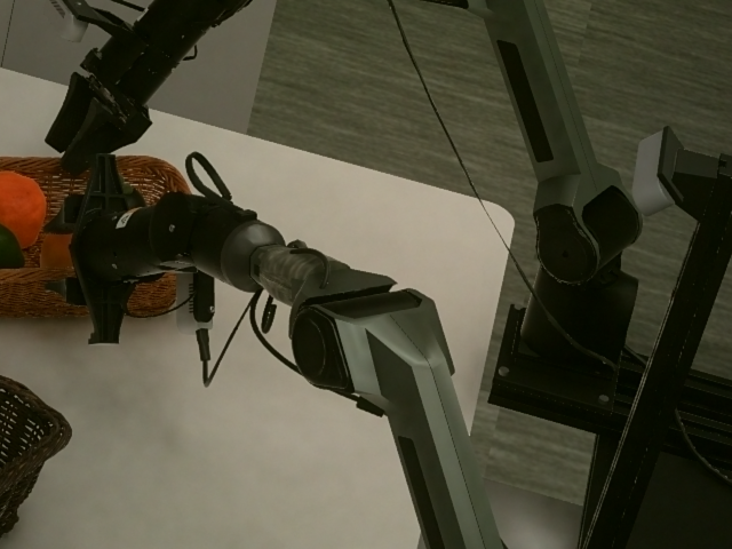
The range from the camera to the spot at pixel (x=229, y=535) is 2.27 m.
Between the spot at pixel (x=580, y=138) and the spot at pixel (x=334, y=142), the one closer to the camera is the spot at pixel (x=580, y=138).
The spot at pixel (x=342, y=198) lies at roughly 2.73 m from the camera.
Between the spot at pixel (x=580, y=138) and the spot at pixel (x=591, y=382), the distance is 0.23 m.
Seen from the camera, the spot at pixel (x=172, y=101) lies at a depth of 3.21 m.
